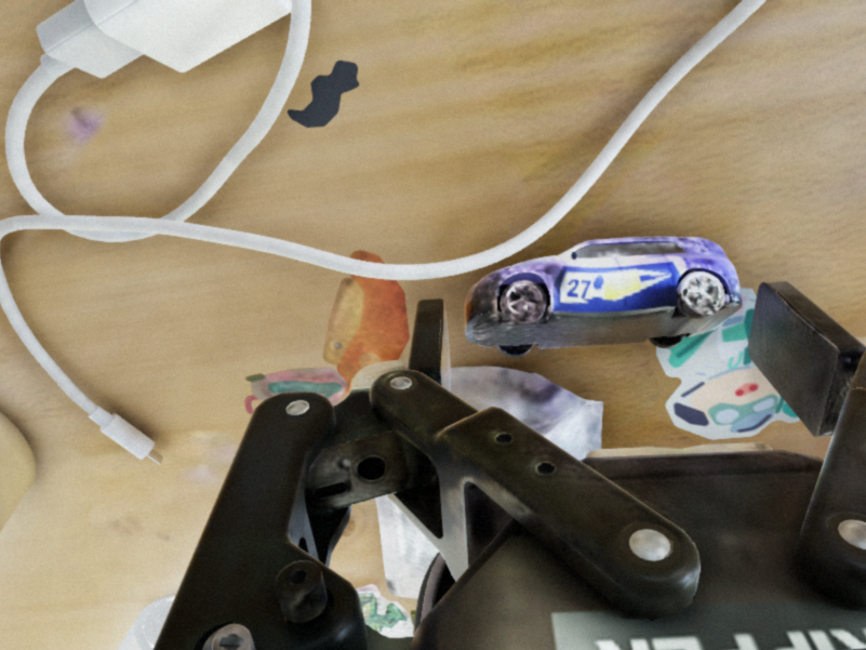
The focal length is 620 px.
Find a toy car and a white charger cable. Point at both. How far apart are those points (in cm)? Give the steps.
Toy car: at (662, 286), depth ≈ 14.8 cm
White charger cable: at (457, 266), depth ≈ 14.5 cm
Offset across the image ≈ 4.9 cm
Depth offset = 14.8 − 14.5 = 0.3 cm
Total distance = √(offset across the image² + depth offset²) = √(4.9² + 0.3²) = 4.9 cm
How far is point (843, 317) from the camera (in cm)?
18.5
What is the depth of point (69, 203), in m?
0.17
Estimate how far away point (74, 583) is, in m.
0.27
